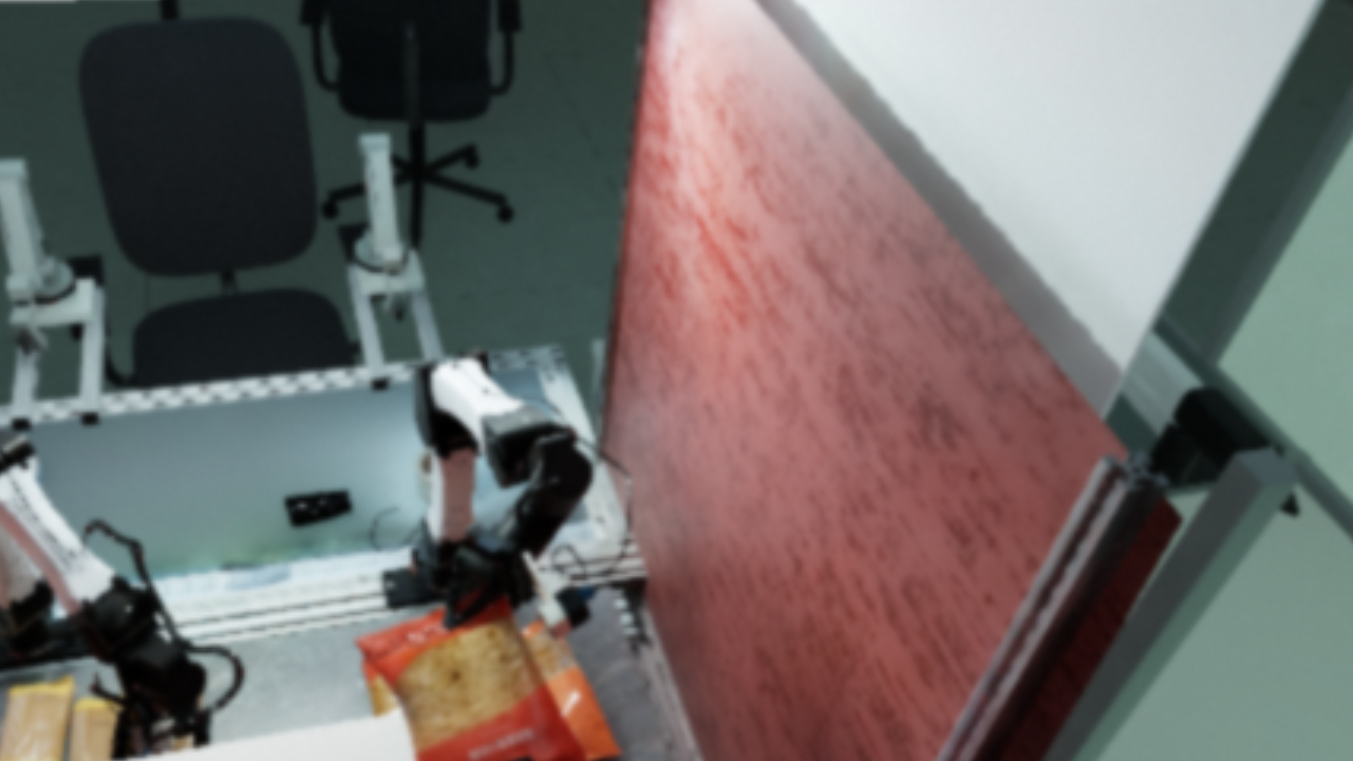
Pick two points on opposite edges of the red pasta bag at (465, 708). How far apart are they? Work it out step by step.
Real span: about 14.4 cm
Endpoints: (408, 733), (543, 675)
Span in the image = sqrt((543 - 408)^2 + (733 - 675)^2) = 147 px
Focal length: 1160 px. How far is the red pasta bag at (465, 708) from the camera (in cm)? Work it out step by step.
Depth = focal length * real span / span in the image = 1160 * 14.4 / 147 = 113.6 cm
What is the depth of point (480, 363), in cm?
146.7
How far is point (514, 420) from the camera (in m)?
1.286
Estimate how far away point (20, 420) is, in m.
1.971
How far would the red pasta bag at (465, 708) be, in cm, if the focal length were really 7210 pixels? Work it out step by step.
Depth = focal length * real span / span in the image = 7210 * 14.4 / 147 = 706.3 cm
